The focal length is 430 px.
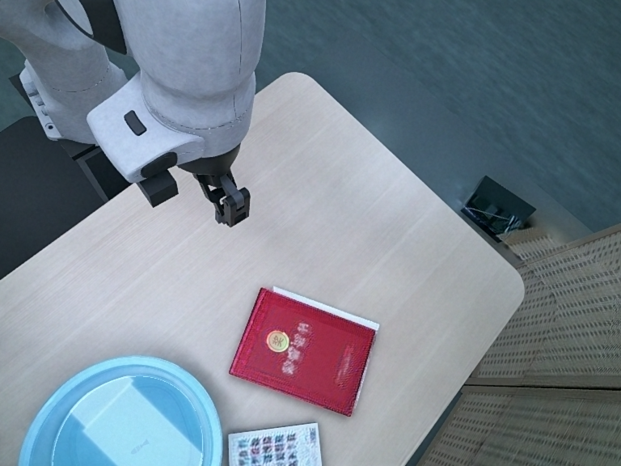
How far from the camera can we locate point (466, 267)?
0.882 meters

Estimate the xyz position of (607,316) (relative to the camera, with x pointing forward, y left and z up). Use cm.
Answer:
(108.7, -74.8, -21.1)

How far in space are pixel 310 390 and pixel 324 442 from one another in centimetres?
8.7

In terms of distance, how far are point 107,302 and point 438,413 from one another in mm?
611

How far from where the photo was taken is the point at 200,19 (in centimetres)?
23.4

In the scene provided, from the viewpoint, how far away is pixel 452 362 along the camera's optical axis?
2.666 feet

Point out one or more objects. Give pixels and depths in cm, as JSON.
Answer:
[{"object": "red certificate booklet", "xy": [280, 332], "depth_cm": 75.6}]

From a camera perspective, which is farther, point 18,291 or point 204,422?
point 18,291

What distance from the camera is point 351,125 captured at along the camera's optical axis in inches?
36.91

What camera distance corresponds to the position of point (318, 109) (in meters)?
0.934

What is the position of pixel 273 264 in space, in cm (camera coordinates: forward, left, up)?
(80.5, 6.9, -5.8)

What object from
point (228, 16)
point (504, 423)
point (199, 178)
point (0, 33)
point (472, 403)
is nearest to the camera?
point (228, 16)

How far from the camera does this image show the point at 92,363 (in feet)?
2.279

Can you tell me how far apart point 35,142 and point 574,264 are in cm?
171.2

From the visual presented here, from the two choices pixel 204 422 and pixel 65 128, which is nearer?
pixel 204 422

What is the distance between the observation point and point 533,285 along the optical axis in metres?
1.471

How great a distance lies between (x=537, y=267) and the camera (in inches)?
59.32

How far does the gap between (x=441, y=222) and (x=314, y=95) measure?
1.269 feet
